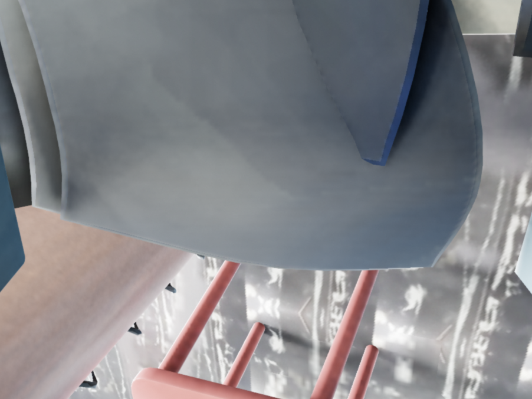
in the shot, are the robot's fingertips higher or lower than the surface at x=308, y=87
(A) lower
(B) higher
(A)
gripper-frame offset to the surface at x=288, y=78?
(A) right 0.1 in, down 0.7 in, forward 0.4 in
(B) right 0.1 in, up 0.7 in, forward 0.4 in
(B)
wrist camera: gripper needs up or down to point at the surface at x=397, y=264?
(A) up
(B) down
(B)
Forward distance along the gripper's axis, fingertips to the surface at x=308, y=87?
0.4 in
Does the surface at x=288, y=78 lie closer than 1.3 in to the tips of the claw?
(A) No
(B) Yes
(B)
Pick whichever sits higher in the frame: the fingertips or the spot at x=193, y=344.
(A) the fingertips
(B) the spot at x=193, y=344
(A)
